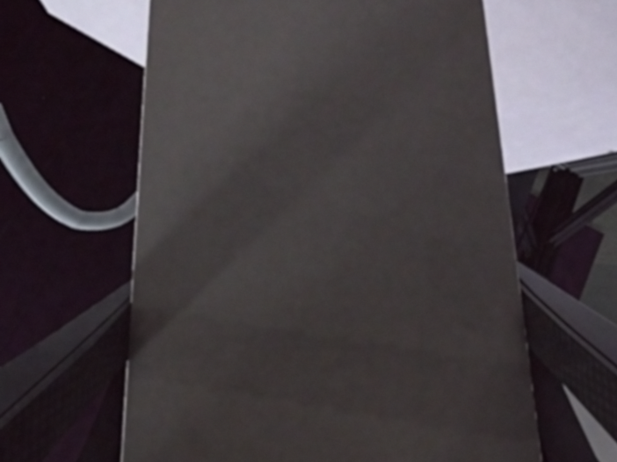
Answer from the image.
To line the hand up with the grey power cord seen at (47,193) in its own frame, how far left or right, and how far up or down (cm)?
10.5 centimetres to the left, 2.2 centimetres down
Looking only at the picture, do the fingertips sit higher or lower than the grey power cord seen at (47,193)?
lower
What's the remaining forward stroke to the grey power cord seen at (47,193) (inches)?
2.9 inches
